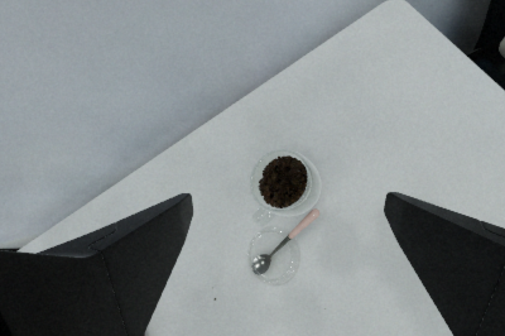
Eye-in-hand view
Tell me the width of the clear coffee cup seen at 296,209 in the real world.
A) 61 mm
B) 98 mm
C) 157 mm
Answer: B
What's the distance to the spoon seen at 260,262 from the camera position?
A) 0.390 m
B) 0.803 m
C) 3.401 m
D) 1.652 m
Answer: A
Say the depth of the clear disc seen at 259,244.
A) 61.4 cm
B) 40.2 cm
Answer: B
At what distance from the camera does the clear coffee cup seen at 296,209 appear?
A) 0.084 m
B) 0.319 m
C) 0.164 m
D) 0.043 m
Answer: B
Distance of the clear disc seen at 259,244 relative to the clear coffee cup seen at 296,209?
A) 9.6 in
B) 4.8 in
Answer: B
